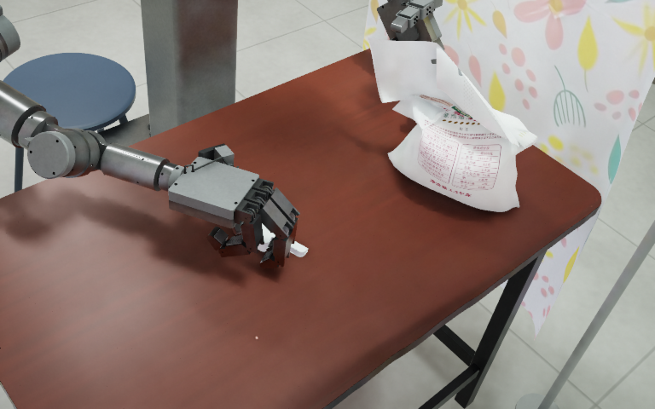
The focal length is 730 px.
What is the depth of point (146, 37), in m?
1.42
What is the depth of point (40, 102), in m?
1.77
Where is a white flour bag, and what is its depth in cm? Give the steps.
Location: (469, 150)
Opposite edges: (373, 66), (518, 200)
Size in the image = √((518 - 373)² + (200 - 66)²) = 197 px
Actual size ≈ 34.0 cm
Distance from the camera = focal length × actual size / size in the image = 730 × 34.0 / 197 = 126.0 cm
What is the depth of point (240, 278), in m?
1.10
